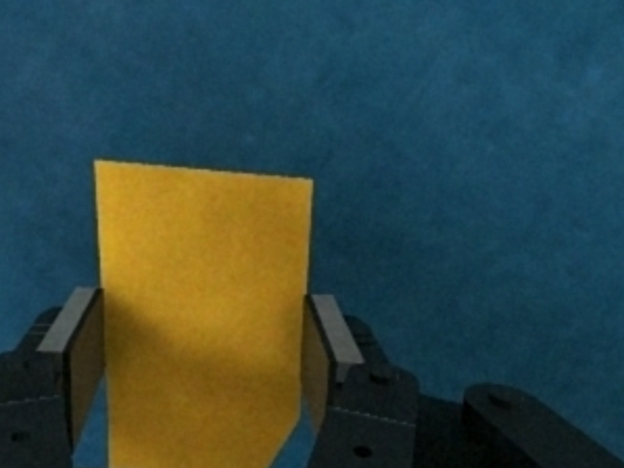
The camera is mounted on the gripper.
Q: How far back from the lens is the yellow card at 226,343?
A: In this image, the depth of the yellow card at 226,343 is roughly 0.154 m.
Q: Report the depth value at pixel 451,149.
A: The distance from the camera to pixel 451,149 is 0.281 m.
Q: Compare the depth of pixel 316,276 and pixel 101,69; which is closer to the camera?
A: Between pixel 316,276 and pixel 101,69, the one more in the foreground is pixel 101,69.
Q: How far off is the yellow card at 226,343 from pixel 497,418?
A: The Euclidean distance from pixel 497,418 to the yellow card at 226,343 measures 0.068 m.
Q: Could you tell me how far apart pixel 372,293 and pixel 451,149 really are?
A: A string stretched from pixel 372,293 to pixel 451,149 would measure 0.071 m.
